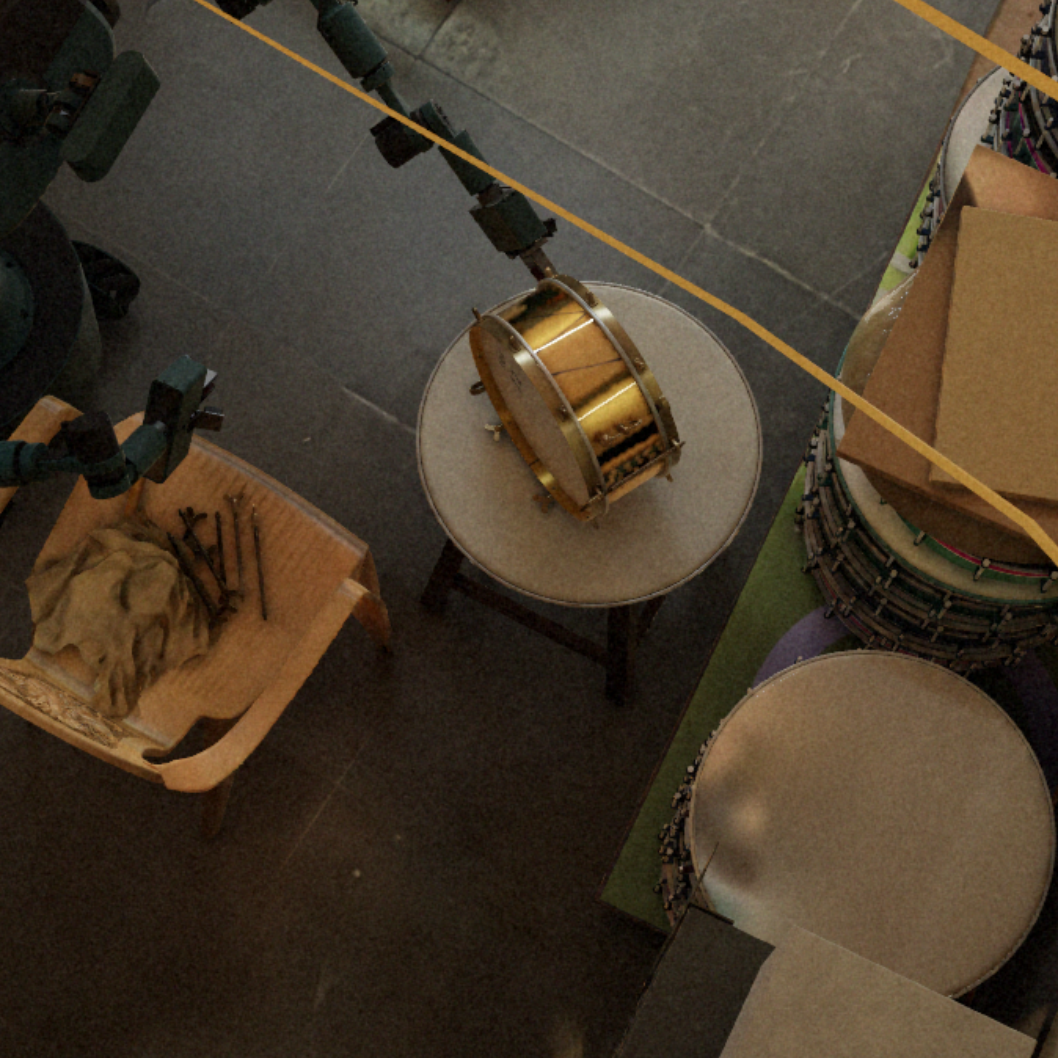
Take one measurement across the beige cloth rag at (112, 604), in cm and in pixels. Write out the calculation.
True size ≈ 21.9 cm
Opposite edges: (72, 552), (165, 674)
Size in the image = sqrt((165 - 72)^2 + (674 - 552)^2) = 153 px
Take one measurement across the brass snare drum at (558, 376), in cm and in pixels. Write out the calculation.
True size ≈ 29.9 cm
Opposite edges: (506, 307), (639, 484)
Size in the image = sqrt((639 - 506)^2 + (484 - 307)^2) = 221 px
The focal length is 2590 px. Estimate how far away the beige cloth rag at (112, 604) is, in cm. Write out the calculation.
Distance = focal length * true size / size in the image = 2590 * 21.9 / 153 = 370.7 cm
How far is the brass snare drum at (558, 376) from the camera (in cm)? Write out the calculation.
Distance = focal length * true size / size in the image = 2590 * 29.9 / 221 = 350.4 cm
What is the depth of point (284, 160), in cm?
433.9
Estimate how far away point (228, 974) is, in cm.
394.2
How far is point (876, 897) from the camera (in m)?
3.461
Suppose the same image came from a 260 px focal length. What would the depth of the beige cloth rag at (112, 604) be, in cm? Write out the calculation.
Distance = focal length * true size / size in the image = 260 * 21.9 / 153 = 37.2 cm
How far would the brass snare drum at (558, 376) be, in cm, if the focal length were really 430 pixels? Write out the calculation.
Distance = focal length * true size / size in the image = 430 * 29.9 / 221 = 58.2 cm
